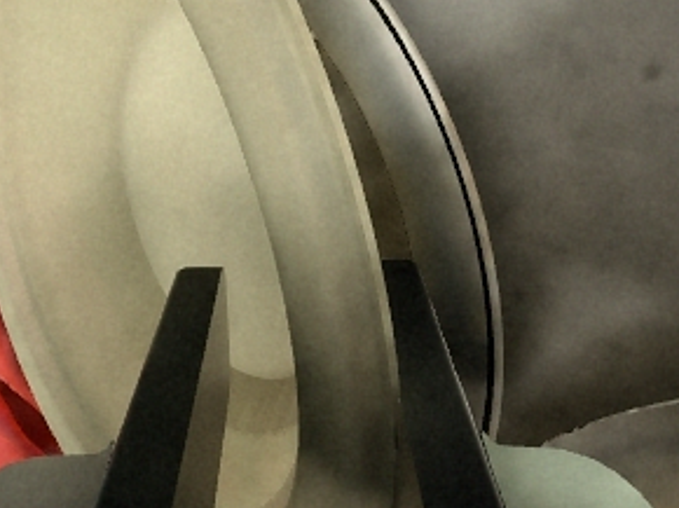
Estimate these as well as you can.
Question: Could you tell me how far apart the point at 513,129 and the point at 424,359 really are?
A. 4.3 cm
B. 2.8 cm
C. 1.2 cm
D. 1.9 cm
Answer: A

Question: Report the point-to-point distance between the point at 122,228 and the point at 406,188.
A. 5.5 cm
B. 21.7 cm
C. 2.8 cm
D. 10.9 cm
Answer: D

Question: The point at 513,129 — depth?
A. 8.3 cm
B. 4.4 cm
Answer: A

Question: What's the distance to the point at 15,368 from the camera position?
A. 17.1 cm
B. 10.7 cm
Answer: A

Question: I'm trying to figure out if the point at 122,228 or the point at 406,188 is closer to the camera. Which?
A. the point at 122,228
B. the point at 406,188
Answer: B

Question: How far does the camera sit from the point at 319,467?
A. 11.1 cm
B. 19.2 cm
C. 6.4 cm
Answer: C

